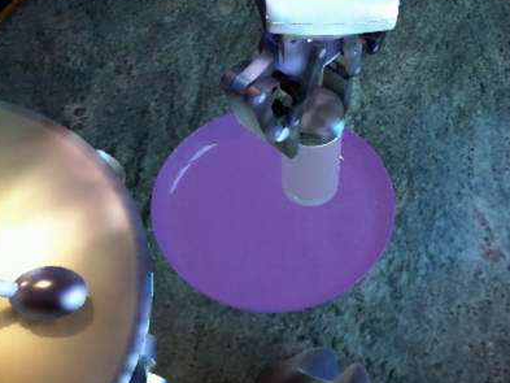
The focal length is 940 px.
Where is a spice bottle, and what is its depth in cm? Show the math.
Location: (300, 178)
Edges: (281, 168), (340, 168)
Size in pixels = 340 - 281 = 59 px
Physical size ~ 4.2 cm
Depth = focal length * physical size / size in pixels = 940 * 4.2 / 59 = 66.9 cm
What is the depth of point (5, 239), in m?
0.323
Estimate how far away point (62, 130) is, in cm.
35.6
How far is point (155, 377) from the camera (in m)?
0.563
